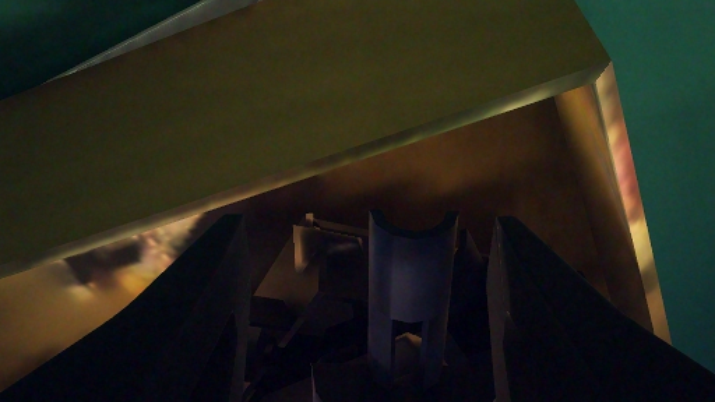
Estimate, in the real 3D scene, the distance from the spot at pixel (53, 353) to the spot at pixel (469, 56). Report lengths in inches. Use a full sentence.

The straight-line distance between the spot at pixel (53, 353) and the spot at pixel (469, 56) is 6.7 inches.

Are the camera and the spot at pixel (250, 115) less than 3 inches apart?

no

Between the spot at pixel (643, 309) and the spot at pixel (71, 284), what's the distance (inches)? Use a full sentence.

A string stretched from the spot at pixel (643, 309) to the spot at pixel (71, 284) would measure 5.8 inches.

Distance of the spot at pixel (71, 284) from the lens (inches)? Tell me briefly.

The depth of the spot at pixel (71, 284) is 8.4 inches.

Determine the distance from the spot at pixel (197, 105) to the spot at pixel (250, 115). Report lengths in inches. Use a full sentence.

The estimated distance from the spot at pixel (250, 115) to the spot at pixel (197, 105) is 0.5 inches.

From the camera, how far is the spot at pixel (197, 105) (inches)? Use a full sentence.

From the viewpoint of this photo, the spot at pixel (197, 105) is 5.7 inches away.

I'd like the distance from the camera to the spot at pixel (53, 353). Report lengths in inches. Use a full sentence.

From where the picture was taken, the spot at pixel (53, 353) is about 9.2 inches away.

